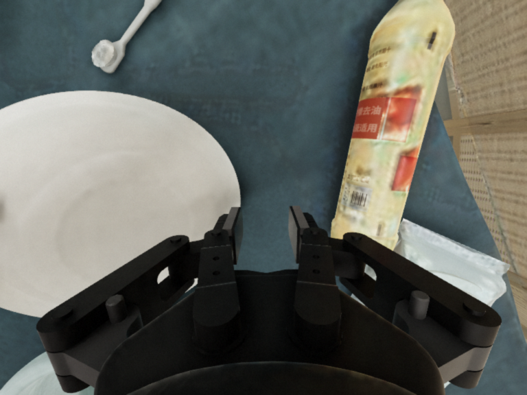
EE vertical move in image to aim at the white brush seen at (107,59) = Up
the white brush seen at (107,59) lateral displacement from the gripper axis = 141 mm left
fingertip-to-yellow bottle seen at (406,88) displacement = 104 mm right, 88 mm up and 46 mm forward
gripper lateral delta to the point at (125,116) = 98 mm left
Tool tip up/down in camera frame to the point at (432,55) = Up
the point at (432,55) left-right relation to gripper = Right
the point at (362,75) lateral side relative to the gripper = Right
